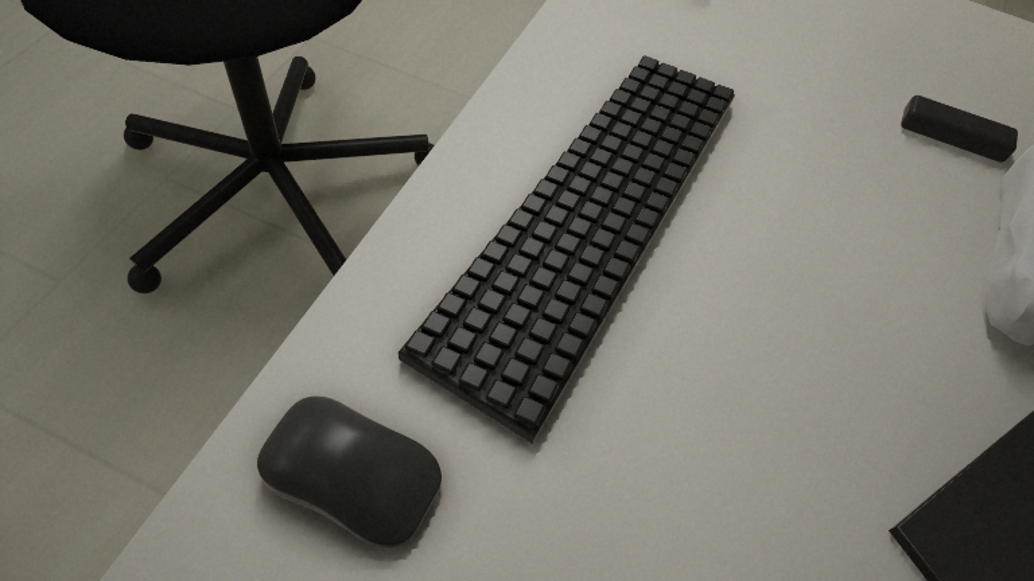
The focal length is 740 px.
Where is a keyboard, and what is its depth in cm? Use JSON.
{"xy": [543, 260], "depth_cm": 50.2}
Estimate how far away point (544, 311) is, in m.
0.474
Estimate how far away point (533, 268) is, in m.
0.498
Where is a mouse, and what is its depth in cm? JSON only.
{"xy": [349, 488], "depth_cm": 39.0}
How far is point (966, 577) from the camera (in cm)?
41.0
